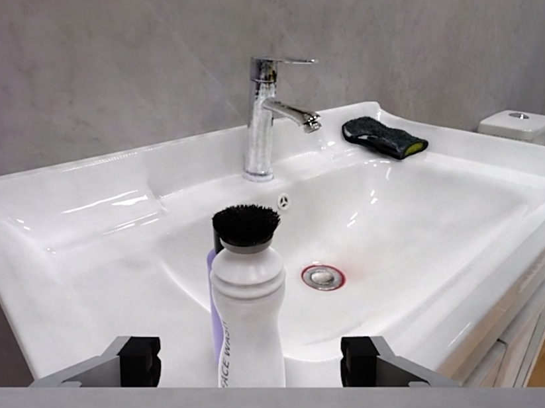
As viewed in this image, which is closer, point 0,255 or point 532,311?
point 0,255

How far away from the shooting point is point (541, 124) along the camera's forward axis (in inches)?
53.96

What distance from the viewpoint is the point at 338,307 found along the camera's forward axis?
1.769ft

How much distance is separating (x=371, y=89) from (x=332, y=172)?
342 mm

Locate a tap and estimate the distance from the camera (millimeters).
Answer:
(260,65), 565 millimeters

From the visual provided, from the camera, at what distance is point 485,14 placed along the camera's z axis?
122.2 centimetres

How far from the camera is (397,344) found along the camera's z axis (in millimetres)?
302

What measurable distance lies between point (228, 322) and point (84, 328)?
16.7cm

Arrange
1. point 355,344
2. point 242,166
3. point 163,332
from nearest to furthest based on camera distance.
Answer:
point 355,344 → point 163,332 → point 242,166

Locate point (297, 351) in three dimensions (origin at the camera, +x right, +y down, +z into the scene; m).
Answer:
(0.026, 0.155, 0.410)

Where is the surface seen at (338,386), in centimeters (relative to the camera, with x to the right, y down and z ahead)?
(4.6, 12.9, 27.6)

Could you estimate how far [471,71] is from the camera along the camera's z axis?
128.5cm

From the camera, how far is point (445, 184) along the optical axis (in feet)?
2.280

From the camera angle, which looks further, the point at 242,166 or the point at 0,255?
the point at 242,166

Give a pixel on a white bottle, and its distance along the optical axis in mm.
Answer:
(242,360), 218 mm

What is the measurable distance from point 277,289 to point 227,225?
0.045 metres

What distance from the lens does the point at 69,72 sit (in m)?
0.490

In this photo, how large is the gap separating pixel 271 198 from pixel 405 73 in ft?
2.052

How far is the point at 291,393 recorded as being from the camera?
0.294 ft
